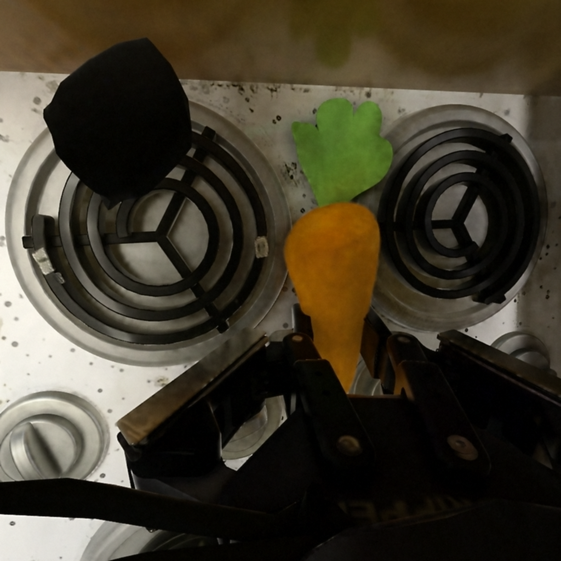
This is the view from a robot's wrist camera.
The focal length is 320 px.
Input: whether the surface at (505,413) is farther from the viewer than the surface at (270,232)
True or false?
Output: false
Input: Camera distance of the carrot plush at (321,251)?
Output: about 13.9 centimetres
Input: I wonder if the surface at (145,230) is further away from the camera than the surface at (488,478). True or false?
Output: true
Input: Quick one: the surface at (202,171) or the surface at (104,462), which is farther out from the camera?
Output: the surface at (104,462)
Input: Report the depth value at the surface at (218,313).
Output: about 15.7 centimetres
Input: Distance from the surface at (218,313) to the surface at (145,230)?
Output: about 5.4 centimetres
